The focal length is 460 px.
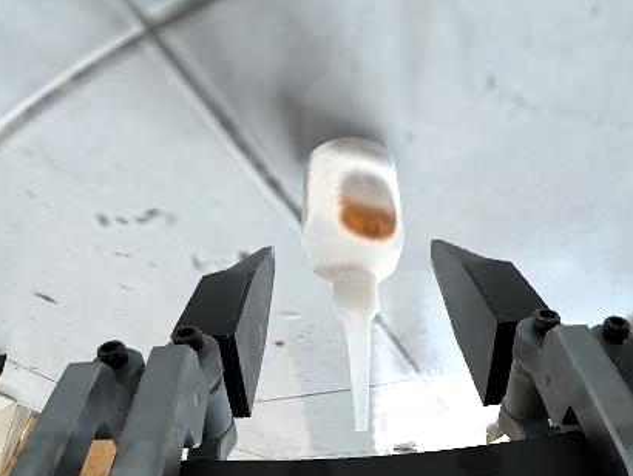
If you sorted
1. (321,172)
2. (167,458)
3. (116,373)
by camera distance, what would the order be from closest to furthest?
(167,458) → (116,373) → (321,172)

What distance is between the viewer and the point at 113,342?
0.071 metres

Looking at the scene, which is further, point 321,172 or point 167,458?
point 321,172

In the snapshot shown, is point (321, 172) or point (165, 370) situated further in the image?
point (321, 172)

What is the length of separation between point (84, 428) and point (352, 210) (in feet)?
0.287

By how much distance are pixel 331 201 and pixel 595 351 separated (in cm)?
8.3

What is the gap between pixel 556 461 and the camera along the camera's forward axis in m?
0.044

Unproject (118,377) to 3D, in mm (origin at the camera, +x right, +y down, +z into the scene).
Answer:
(-32, 22, 67)

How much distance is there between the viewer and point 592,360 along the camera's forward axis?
5.2cm

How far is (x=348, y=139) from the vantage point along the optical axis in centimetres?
13.7

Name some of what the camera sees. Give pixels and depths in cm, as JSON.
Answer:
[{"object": "white glue bottle", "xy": [363, 206], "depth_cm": 12.2}]

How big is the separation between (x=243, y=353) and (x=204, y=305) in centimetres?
1.3

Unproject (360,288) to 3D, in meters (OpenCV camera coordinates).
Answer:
(0.011, 0.013, 0.118)

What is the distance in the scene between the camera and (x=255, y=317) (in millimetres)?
101

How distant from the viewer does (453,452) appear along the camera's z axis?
48mm

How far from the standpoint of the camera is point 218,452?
0.238 ft

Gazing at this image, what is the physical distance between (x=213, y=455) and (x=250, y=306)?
0.034 meters

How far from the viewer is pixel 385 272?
0.415ft
